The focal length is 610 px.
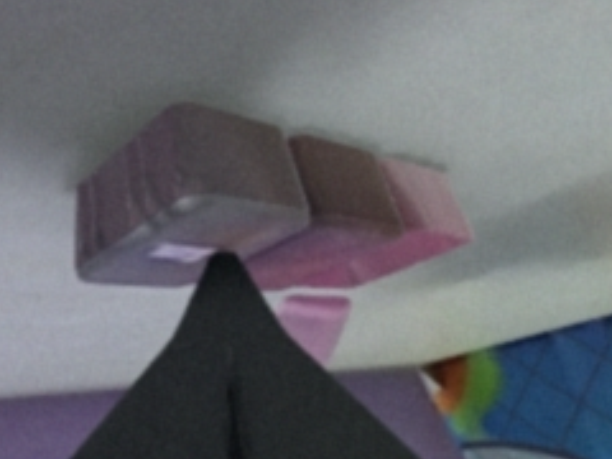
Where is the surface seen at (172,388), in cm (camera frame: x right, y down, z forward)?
(-1.6, 1.8, 6.9)

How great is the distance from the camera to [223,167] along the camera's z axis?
9.5 centimetres

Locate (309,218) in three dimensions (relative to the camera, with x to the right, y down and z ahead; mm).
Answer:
(0, -2, 111)

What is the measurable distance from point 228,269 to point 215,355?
0.029 meters

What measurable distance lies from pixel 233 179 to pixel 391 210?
0.042 meters

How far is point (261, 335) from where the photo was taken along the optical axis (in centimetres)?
8.1

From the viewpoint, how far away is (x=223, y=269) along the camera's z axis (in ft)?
0.339

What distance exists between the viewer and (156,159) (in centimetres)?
9.5

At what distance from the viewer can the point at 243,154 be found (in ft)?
0.328

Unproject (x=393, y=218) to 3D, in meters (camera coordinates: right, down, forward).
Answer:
(0.016, -0.003, 0.126)

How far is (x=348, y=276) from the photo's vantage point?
0.567ft

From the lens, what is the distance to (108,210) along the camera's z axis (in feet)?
0.340

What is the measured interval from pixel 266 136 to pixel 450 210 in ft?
0.185

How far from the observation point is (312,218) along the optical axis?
0.111 meters

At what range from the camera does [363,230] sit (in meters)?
0.119

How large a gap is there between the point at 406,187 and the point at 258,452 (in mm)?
86
